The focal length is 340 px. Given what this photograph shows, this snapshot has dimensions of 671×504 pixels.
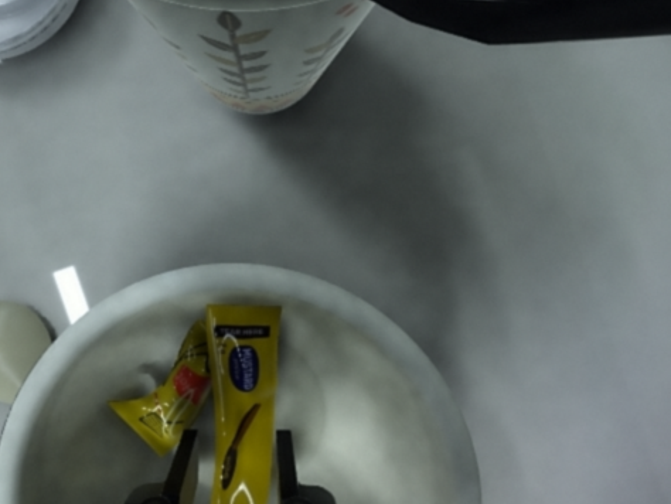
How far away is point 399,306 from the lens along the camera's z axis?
174 mm

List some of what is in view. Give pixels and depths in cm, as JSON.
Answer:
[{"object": "yellow packet", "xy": [251, 365], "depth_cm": 14.1}]

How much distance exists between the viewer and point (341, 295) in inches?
4.41

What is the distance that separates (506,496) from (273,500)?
107 mm

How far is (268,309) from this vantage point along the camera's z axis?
13.7 cm

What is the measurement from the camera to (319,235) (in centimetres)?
16.1

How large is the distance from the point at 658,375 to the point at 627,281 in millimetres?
45

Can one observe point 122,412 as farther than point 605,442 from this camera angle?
No

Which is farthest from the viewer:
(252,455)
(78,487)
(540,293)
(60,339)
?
(540,293)

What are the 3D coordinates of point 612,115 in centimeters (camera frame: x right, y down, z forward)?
(11.9, -6.5, 18.3)

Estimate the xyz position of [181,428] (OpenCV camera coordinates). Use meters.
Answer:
(-0.069, 0.076, 0.148)

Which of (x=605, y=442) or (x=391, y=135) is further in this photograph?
(x=605, y=442)

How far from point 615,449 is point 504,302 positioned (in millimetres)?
84

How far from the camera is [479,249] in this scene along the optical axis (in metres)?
0.178

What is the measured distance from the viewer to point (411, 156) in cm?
16.6

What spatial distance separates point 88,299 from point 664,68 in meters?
0.283

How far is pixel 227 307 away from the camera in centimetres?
13.3

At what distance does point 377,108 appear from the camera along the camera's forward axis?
159 mm
